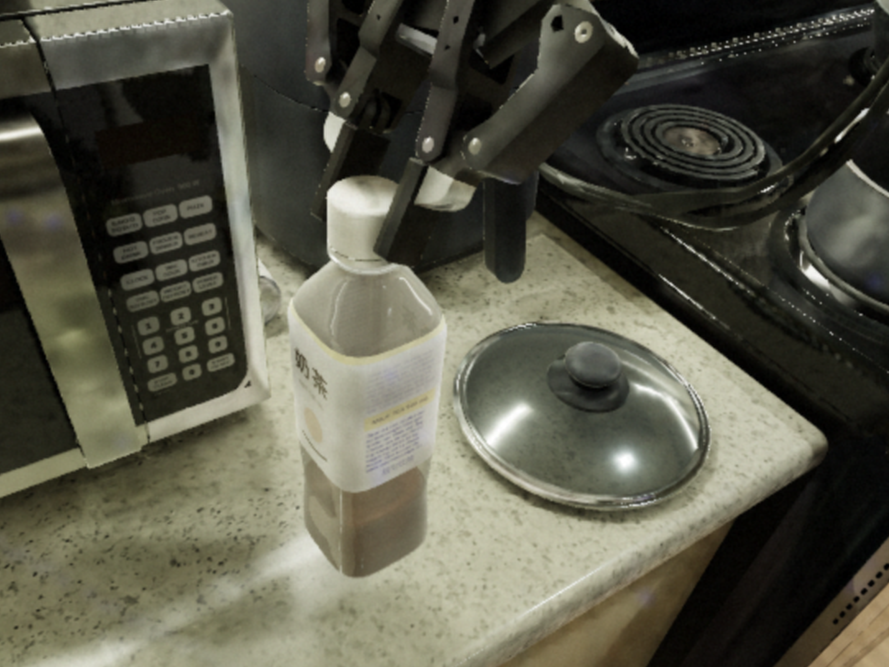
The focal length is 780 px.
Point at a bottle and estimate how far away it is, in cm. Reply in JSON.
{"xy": [395, 357], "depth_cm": 31.8}
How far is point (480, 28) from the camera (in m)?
0.258
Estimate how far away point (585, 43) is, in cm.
23.4
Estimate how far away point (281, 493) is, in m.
0.526
